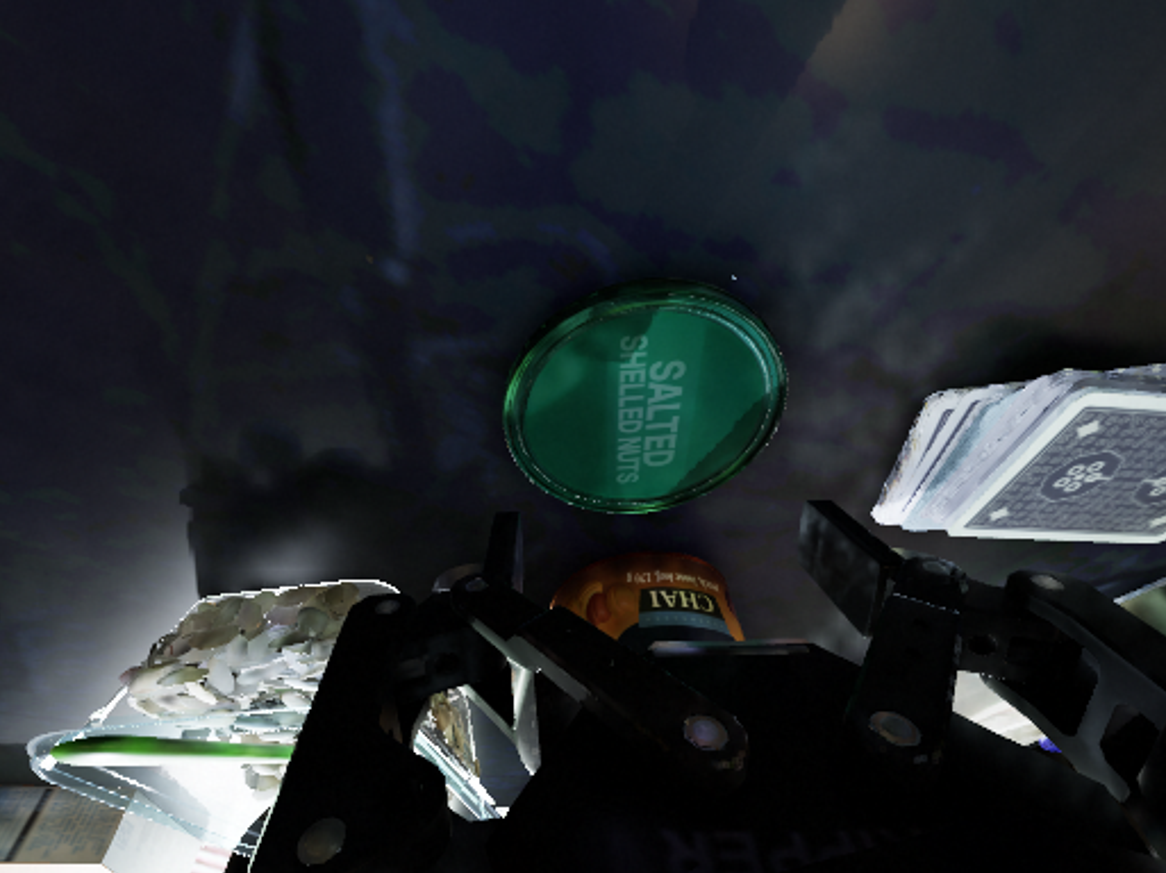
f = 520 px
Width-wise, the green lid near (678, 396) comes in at 86 mm.
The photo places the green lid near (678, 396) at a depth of 157 mm.
